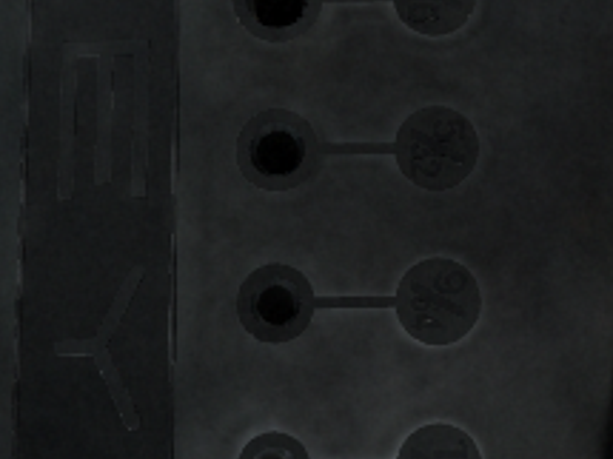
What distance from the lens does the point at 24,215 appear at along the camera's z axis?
0.106 m

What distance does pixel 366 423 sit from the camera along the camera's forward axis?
0.102 m

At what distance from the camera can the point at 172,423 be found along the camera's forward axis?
103mm

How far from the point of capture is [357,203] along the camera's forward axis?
0.104 m

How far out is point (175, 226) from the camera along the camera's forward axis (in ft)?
0.344

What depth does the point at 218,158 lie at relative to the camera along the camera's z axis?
0.105m

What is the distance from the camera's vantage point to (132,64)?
0.350 feet

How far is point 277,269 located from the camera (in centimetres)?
10.4

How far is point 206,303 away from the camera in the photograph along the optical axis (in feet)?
0.342
